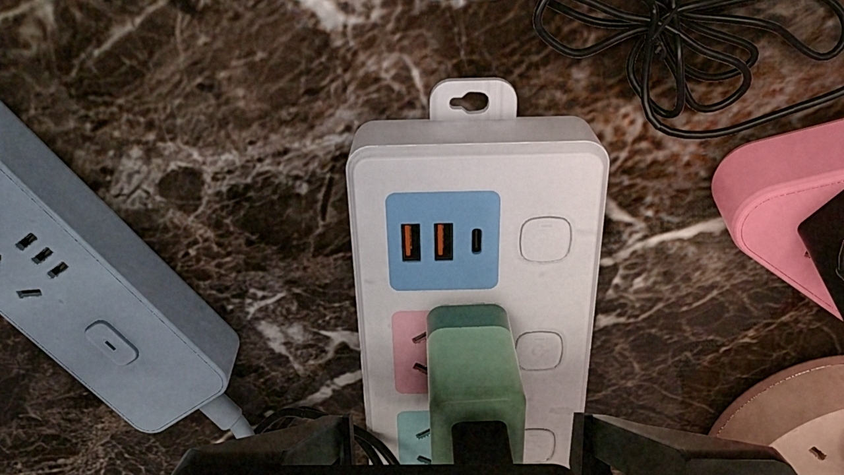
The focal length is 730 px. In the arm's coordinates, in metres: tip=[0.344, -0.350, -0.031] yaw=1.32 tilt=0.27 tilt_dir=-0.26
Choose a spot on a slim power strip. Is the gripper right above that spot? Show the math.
Slim power strip: at (51, 240)
Where the gripper would land: (458, 369)
Gap right in the image ≈ -0.127 m
Gap up in the image ≈ 0.037 m
Image right, in the arm's axes = (cos(yaw), sin(yaw)) = (cos(1.32), sin(1.32)) = (0.248, 0.969)
Image up, in the arm's axes = (-sin(yaw), cos(yaw)) = (-0.969, 0.248)
Move = gap right · image right + gap up · image up = -0.127 · (0.248, 0.969) + 0.037 · (-0.969, 0.248) = (-0.067, -0.114) m
Target = tip + move = (0.344, -0.350) + (-0.067, -0.114) = (0.277, -0.464) m
Length of the move = √((-0.067)² + (-0.114)²) = 0.132 m
Lined up (within 0.02 m)? 0.132 ≥ 0.02, so no
